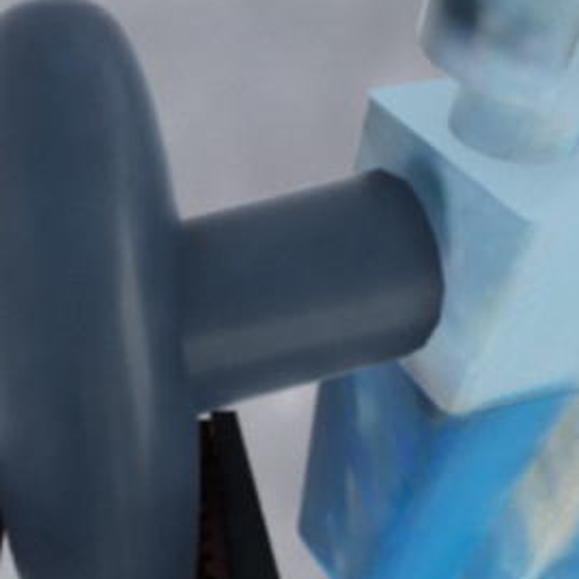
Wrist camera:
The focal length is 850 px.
camera-to-surface at column 450, row 149 distance	12.4 cm
camera-to-surface at column 57, row 250 distance	10.4 cm
camera-to-surface at column 575, row 265 distance	12.1 cm
camera-to-surface at column 102, row 382 distance	10.6 cm
camera-to-surface at column 237, row 399 distance	12.6 cm
camera-to-surface at column 132, row 181 distance	10.7 cm
the surface at column 567, row 270 distance from viewpoint	12.1 cm
Euclidean the surface at column 102, row 382–the surface at column 567, row 270	6.3 cm
